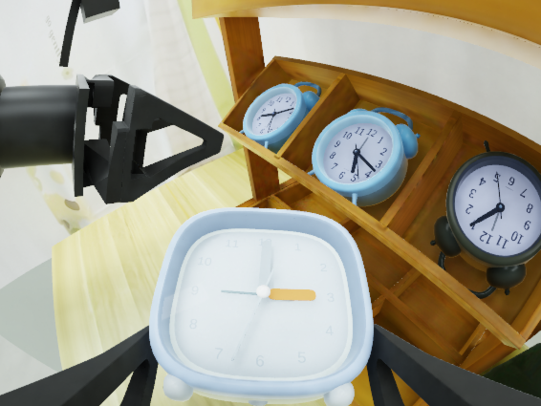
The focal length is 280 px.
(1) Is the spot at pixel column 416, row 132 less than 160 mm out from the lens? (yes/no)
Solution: No.
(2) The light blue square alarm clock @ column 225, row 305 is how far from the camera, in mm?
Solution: Estimated at 104 mm.
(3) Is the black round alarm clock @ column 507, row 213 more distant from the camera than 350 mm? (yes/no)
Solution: No.
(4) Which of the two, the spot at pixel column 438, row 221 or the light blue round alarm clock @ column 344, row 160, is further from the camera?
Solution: My answer is the light blue round alarm clock @ column 344, row 160.
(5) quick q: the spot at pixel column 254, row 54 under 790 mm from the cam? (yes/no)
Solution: Yes.
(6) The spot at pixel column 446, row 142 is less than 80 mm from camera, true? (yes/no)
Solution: No.
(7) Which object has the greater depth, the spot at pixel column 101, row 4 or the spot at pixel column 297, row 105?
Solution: The more distant is the spot at pixel column 297, row 105.
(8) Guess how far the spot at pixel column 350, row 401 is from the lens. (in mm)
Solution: Around 79 mm.
